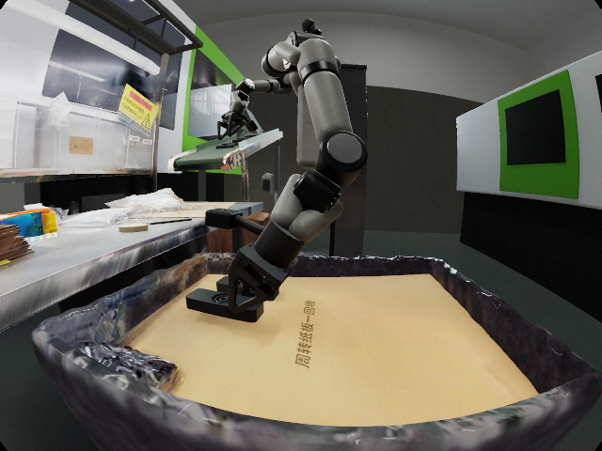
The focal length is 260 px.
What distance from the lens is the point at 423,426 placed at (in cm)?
11.9

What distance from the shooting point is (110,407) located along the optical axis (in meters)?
0.134

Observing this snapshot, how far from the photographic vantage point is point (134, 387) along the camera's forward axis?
5.60 inches

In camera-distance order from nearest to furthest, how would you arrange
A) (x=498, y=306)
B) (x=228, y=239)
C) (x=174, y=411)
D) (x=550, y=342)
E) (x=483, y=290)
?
(x=174, y=411) → (x=550, y=342) → (x=498, y=306) → (x=483, y=290) → (x=228, y=239)

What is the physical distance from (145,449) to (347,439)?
20.7 centimetres

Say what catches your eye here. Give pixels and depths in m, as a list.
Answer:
- green conveyor belt (206,157): 1.315 m

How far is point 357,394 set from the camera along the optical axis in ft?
0.753

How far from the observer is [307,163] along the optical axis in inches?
31.16

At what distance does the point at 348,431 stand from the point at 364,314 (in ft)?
0.966

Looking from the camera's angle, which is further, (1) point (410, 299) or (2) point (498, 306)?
(1) point (410, 299)

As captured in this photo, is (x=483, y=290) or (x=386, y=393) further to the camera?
(x=483, y=290)

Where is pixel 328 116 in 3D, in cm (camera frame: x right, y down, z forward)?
(3.8, -15.1, 32.8)

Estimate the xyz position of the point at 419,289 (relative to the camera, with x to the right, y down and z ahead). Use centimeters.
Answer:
(25.6, 14.0, 50.2)

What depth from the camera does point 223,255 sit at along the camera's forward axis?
0.598 metres

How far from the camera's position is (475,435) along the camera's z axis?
0.101m

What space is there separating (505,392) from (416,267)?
16.70 inches

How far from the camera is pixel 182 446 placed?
129 mm

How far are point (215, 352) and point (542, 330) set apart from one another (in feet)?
1.394
